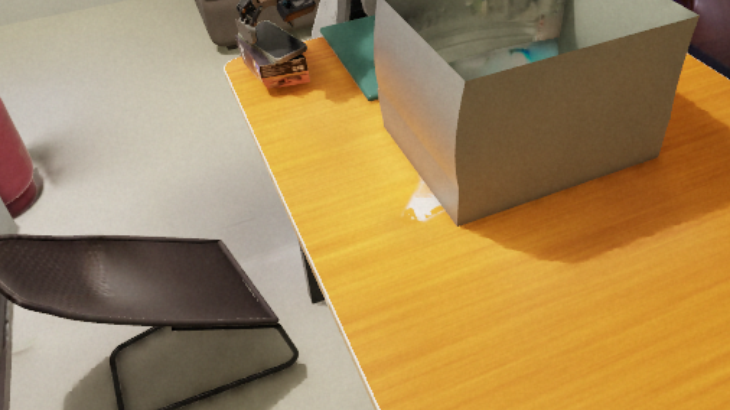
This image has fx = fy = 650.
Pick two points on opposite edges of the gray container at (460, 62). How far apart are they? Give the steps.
True span ≈ 52.7 cm
Edge pixels: (383, 121), (699, 16)
Span in the image = √((699 - 383)² + (121 - 16)²) = 333 px
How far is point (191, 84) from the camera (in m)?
2.833
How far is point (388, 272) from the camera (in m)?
0.960
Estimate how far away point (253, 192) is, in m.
2.268
